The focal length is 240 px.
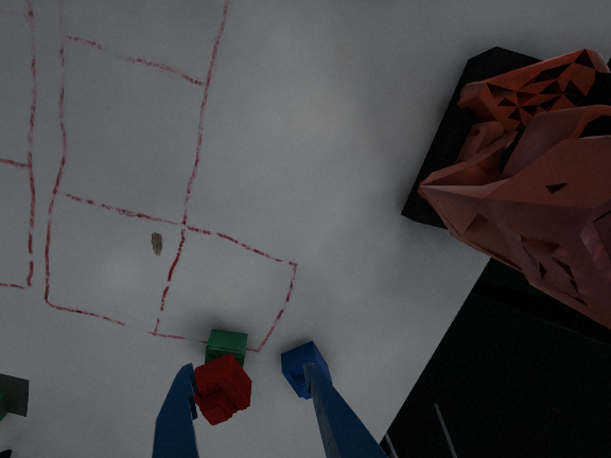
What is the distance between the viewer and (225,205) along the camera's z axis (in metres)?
0.17

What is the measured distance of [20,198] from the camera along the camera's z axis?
13.7 cm

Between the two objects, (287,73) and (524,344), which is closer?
(287,73)

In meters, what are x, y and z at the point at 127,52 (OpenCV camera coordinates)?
(-0.110, -0.108, 0.126)

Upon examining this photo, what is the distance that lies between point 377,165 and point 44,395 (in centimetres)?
37.0

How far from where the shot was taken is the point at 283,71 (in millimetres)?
146

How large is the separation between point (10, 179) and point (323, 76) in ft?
0.75

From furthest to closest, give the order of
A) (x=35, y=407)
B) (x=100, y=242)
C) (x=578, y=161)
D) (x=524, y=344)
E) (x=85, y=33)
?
(x=524, y=344), (x=35, y=407), (x=100, y=242), (x=85, y=33), (x=578, y=161)

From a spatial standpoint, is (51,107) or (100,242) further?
(100,242)

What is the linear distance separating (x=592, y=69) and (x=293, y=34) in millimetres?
153

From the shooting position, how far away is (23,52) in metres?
0.12

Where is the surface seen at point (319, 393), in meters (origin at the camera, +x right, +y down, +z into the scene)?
(0.003, 0.064, 0.095)

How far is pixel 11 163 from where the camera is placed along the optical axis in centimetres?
13.0

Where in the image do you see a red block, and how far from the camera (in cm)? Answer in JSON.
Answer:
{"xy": [229, 392], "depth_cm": 15.3}

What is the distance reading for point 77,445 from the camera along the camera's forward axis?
8.46 inches

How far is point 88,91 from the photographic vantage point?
0.419ft

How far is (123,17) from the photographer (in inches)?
4.77

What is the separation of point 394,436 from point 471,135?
1.81 m
